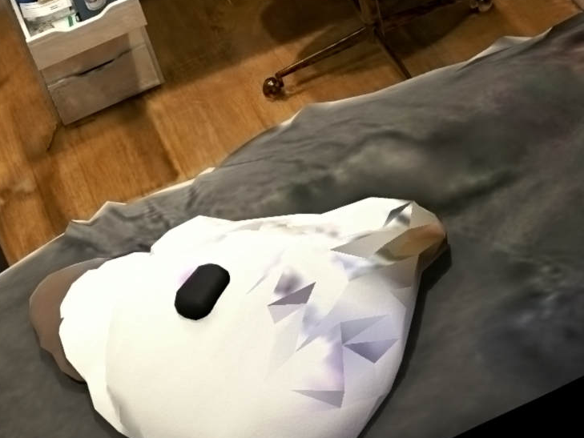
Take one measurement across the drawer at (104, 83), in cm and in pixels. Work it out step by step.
True size ≈ 32.2 cm
Edges: (56, 105), (152, 63)
Size in the image = √((152 - 56)² + (105 - 63)²) = 105 px
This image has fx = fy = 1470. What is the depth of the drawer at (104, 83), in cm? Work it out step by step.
Distance from the camera = focal length × true size / size in the image = 1470 × 32.2 / 105 = 450.8 cm
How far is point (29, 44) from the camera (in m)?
3.958
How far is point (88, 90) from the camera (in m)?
4.514
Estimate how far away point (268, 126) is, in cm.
435.1
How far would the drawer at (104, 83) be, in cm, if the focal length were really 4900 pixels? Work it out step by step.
Distance from the camera = focal length × true size / size in the image = 4900 × 32.2 / 105 = 1502.7 cm
